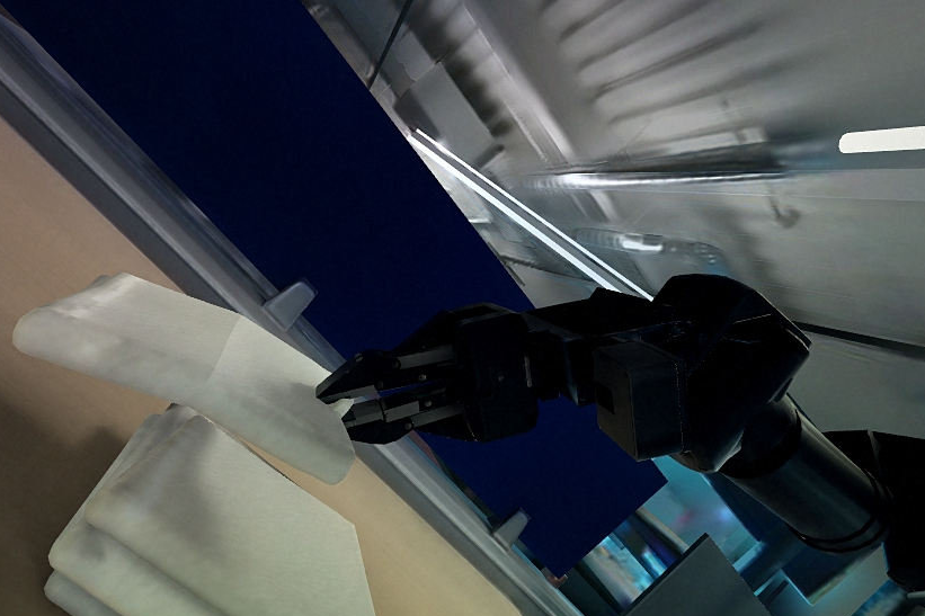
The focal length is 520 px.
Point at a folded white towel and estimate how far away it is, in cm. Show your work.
Position in the image: (183, 355)
Endpoints: (55, 300), (343, 425)
Size in the image = sqrt((343 - 55)^2 + (425 - 300)^2) = 314 px
Physical size: about 14.8 cm
Distance from the camera = focal length * physical size / size in the image = 520 * 14.8 / 314 = 24.5 cm
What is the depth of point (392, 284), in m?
0.838
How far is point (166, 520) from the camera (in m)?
0.250
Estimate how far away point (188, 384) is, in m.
0.223
